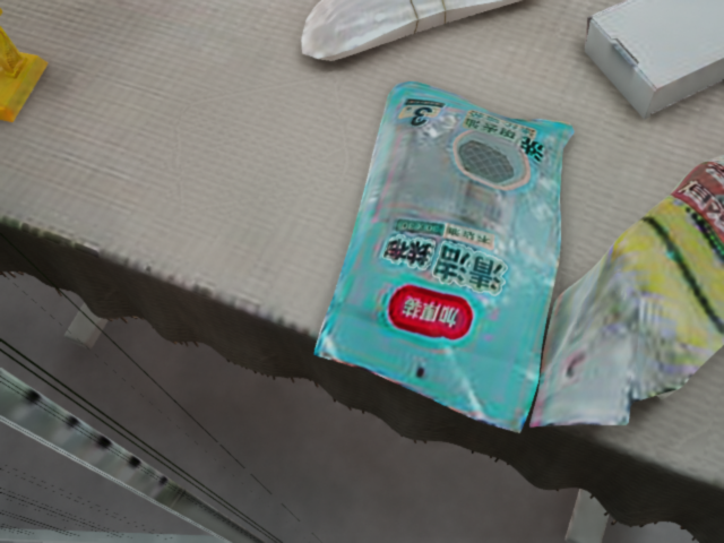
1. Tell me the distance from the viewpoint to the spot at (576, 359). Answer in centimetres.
53 centimeters
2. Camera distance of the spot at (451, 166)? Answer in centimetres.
62 centimeters
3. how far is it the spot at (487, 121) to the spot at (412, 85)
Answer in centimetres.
8 centimeters
